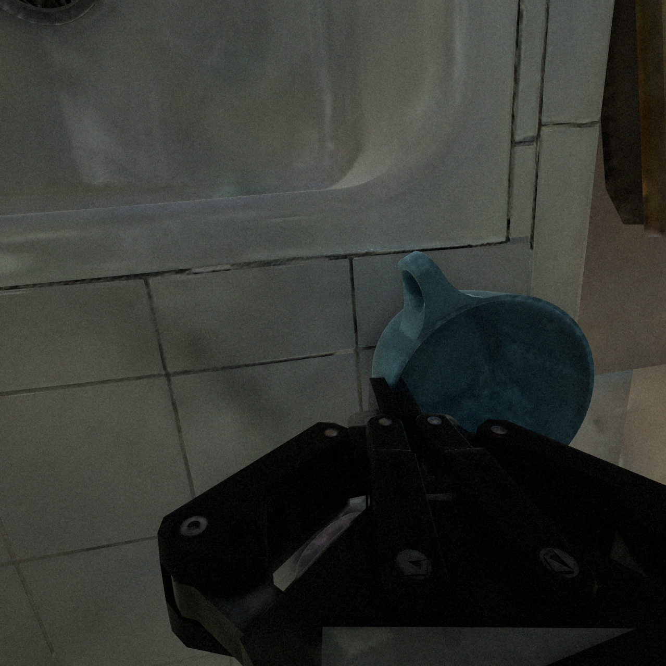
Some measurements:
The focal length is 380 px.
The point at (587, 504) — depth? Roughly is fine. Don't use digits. Eleven centimetres
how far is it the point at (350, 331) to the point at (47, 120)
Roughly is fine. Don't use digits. Thirty-five centimetres
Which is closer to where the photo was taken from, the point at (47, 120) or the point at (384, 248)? The point at (384, 248)
